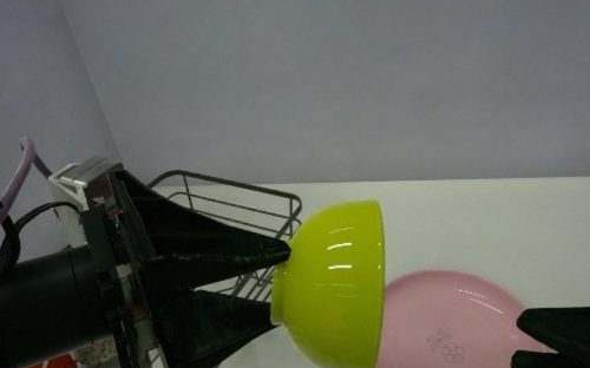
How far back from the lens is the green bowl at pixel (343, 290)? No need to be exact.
Around 23 centimeters.

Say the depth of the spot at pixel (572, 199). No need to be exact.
Around 69 centimeters.

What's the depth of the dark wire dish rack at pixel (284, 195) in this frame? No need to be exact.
Around 62 centimeters.

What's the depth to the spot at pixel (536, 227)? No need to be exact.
Around 65 centimeters.

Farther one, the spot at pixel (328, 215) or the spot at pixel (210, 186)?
The spot at pixel (210, 186).

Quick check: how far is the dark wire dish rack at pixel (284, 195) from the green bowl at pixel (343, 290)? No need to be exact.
Around 39 centimeters.

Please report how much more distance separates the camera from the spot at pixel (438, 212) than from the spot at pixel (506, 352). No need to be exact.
Around 22 centimeters.

